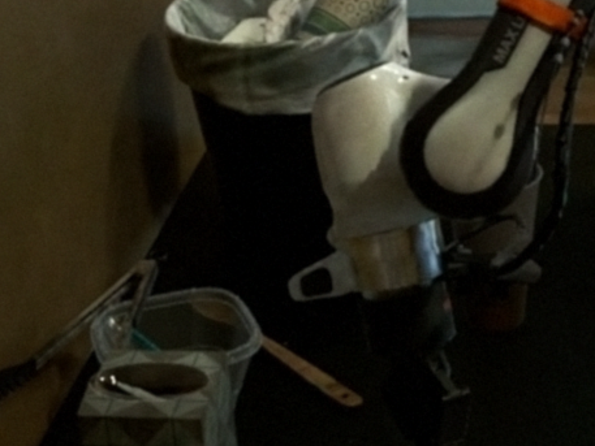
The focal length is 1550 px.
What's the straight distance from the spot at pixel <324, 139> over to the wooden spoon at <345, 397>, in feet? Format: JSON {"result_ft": 1.2}
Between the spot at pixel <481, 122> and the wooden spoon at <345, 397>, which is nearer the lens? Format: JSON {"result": "spot at pixel <481, 122>"}
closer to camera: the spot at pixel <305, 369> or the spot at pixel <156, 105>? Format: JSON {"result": "spot at pixel <305, 369>"}
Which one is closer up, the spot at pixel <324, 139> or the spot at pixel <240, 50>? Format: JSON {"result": "spot at pixel <324, 139>"}
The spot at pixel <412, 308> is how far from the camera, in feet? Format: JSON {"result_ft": 4.2}
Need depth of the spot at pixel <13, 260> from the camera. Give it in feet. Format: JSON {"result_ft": 4.8}
